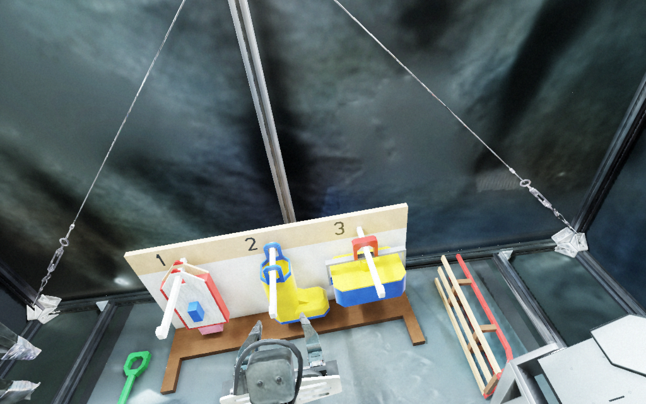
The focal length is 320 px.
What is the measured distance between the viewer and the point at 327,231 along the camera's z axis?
1.773 ft

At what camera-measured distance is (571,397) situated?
195 mm

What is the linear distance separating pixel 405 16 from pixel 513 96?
0.728 ft

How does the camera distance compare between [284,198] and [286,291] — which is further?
[284,198]

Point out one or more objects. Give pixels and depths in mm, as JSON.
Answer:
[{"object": "spade", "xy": [146, 362], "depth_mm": 596}, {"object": "toy", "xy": [369, 294], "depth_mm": 529}]

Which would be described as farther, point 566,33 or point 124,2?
point 566,33

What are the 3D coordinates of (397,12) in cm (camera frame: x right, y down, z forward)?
(9.9, -25.2, 42.4)

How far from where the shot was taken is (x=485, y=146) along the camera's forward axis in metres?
0.56

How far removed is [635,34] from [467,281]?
0.45 metres

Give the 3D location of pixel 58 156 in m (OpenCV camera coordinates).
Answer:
(-0.427, -0.073, 0.515)

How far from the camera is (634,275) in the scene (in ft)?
1.98

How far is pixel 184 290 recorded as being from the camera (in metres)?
0.52

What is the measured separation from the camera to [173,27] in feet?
1.37

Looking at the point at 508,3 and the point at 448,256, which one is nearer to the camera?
the point at 508,3

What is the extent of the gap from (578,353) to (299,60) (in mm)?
434

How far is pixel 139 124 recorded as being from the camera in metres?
0.49

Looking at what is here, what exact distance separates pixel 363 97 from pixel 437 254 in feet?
1.32

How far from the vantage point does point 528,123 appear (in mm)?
537
